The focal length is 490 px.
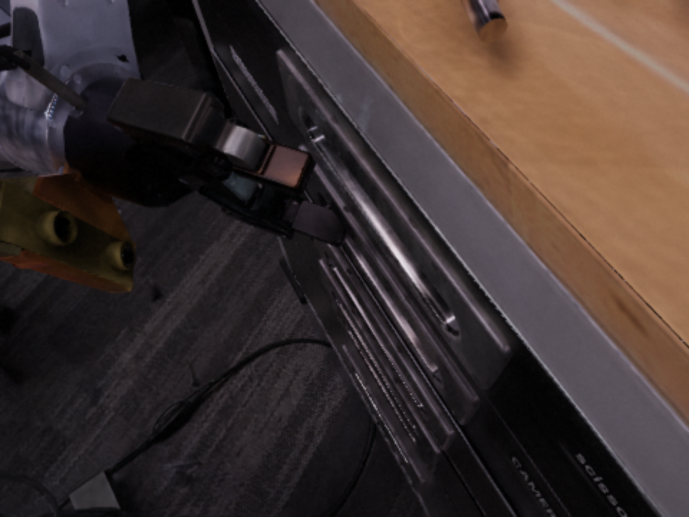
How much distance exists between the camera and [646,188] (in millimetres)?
120

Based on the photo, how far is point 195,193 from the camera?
4.126ft

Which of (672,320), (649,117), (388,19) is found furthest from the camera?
(388,19)

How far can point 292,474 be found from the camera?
0.913 meters

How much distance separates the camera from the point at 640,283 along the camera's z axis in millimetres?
107

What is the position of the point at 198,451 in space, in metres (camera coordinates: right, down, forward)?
(-0.275, 0.366, 0.946)

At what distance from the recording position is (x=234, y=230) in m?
1.193

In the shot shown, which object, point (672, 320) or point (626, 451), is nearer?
point (672, 320)

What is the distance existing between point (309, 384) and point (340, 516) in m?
0.245

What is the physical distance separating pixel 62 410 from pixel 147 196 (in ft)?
2.918

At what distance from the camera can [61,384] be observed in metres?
1.033

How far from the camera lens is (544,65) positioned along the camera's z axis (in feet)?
0.472

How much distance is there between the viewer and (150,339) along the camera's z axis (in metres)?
1.068

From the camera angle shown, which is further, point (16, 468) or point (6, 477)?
point (16, 468)

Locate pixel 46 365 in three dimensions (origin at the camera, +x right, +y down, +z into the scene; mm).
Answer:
(-622, 224, 1055)

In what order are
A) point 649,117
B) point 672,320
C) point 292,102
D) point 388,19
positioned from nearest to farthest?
point 672,320 < point 649,117 < point 388,19 < point 292,102

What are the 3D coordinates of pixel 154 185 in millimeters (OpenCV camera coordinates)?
(-119, -45, 314)

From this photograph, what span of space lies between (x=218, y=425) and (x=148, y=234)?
1.649ft

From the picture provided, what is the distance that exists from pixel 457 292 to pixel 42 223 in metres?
0.229

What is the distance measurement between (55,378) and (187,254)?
36.6cm

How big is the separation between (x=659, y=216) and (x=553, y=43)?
6.5 centimetres

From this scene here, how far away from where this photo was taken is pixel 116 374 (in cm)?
103.5

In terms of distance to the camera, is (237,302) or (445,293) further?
(237,302)
